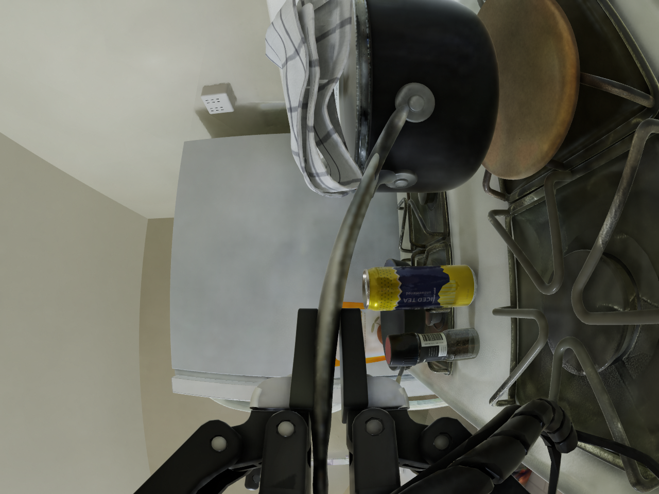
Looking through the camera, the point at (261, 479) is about 6cm away.
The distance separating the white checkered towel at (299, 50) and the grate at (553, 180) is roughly 20cm.
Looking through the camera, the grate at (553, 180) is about 19cm away.
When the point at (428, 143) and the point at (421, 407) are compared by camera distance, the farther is the point at (421, 407).
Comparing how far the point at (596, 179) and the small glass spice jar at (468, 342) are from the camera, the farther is the small glass spice jar at (468, 342).
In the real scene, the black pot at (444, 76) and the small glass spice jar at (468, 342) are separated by 32cm, point to point.
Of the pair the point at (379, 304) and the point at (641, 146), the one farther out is the point at (379, 304).
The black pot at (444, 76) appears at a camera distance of 15cm.
